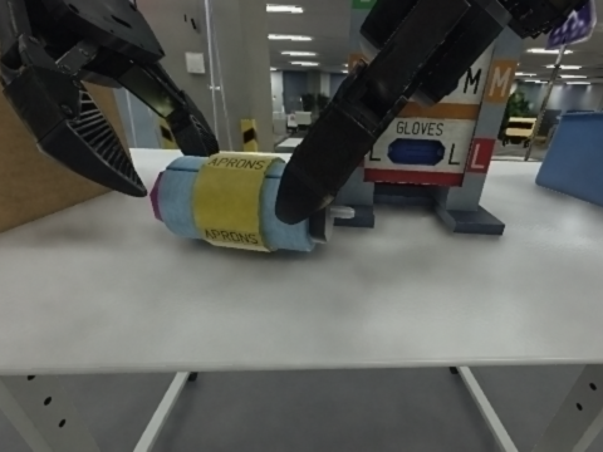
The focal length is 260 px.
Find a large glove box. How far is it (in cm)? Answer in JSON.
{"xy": [444, 146], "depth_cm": 26.8}
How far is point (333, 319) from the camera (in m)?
0.153
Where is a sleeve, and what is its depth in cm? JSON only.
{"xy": [233, 199], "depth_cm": 17.9}
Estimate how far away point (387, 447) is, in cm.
76.8
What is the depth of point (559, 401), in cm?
91.2
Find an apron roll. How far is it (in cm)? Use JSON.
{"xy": [180, 195], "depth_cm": 18.8}
